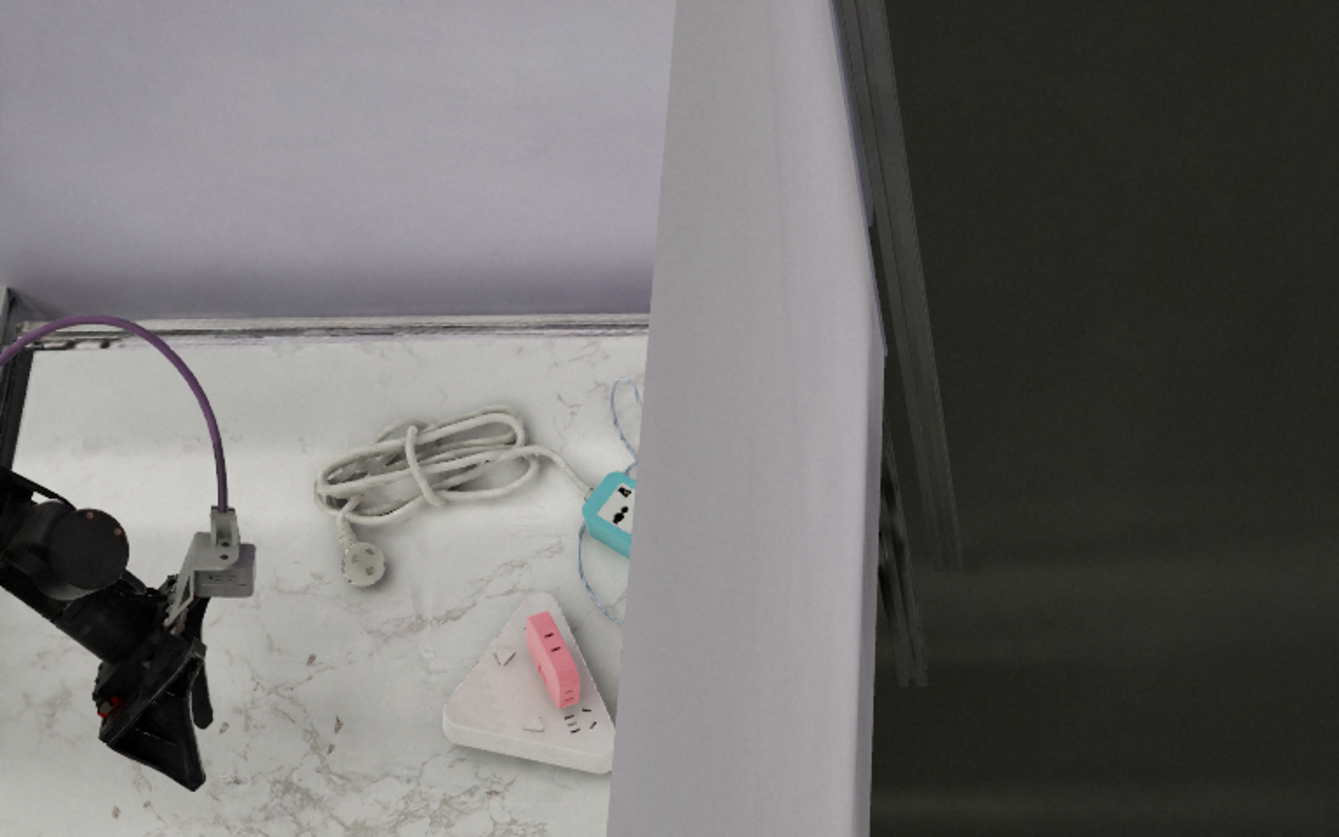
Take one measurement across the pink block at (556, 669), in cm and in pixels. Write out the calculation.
Physical size ≈ 7.3 cm
Opposite edges: (530, 615), (573, 702)
Apparent size = √((573 − 530)² + (702 − 615)²) = 97 px
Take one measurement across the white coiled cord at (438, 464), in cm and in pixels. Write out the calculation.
Physical size ≈ 17.5 cm
Opposite edges: (336, 531), (519, 413)
Apparent size = √((519 − 336)² + (531 − 413)²) = 218 px
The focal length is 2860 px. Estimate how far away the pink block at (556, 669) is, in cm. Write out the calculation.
Distance from the camera = focal length × physical size ÷ apparent size = 2860 × 7.3 ÷ 97 = 215.2 cm
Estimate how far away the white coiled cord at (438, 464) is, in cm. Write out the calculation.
Distance from the camera = focal length × physical size ÷ apparent size = 2860 × 17.5 ÷ 218 = 229.6 cm
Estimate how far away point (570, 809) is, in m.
2.17
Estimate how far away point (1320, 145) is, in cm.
324.9
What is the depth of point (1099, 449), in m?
3.11
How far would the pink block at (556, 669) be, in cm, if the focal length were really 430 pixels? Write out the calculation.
Distance from the camera = focal length × physical size ÷ apparent size = 430 × 7.3 ÷ 97 = 32.4 cm
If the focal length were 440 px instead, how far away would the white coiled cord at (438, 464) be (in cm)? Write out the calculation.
Distance from the camera = focal length × physical size ÷ apparent size = 440 × 17.5 ÷ 218 = 35.3 cm
